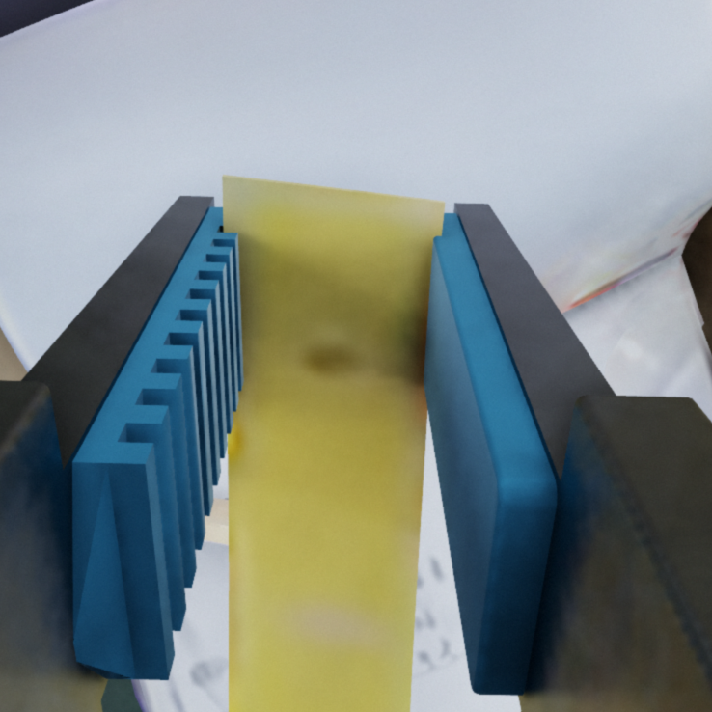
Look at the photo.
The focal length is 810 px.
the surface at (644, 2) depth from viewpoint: 12.9 centimeters
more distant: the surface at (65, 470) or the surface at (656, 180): the surface at (656, 180)
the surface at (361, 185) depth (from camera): 13.7 centimeters
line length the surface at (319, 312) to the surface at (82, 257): 7.6 centimeters
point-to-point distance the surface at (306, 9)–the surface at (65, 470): 11.0 centimeters
